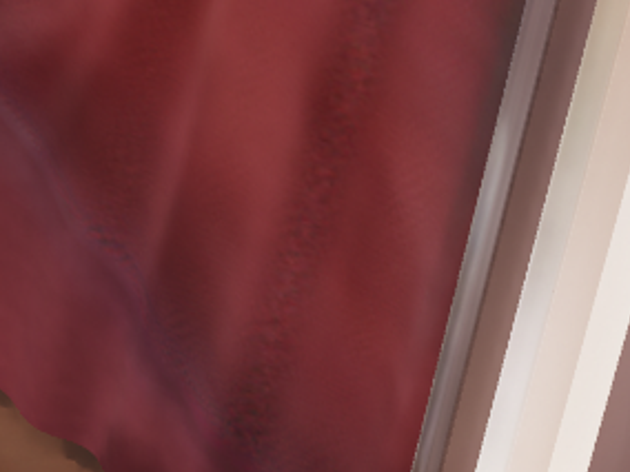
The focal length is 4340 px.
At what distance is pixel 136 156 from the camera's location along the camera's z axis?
8.883 ft

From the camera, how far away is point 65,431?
2.87m

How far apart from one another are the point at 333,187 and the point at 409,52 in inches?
4.77

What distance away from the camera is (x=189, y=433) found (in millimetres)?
2773

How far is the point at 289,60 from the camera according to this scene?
2571 mm

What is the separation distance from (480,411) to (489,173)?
19.5cm

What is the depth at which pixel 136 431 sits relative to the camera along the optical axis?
9.203 ft

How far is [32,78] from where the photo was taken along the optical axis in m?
2.74

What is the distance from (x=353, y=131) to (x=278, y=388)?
21.5 centimetres

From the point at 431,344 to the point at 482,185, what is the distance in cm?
18.3

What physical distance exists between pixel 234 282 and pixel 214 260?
1.9 cm

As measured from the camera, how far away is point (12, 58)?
2744mm

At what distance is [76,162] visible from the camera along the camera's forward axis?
2.74m

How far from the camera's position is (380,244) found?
260.3cm

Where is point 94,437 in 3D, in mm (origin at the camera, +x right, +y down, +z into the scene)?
(-146, 133, 2859)

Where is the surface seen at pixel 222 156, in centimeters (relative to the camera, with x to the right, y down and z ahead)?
(-5.6, -4.9, 264.1)

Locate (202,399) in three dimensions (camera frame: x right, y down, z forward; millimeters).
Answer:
(-71, 104, 2750)

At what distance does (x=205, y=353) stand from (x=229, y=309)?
48 mm
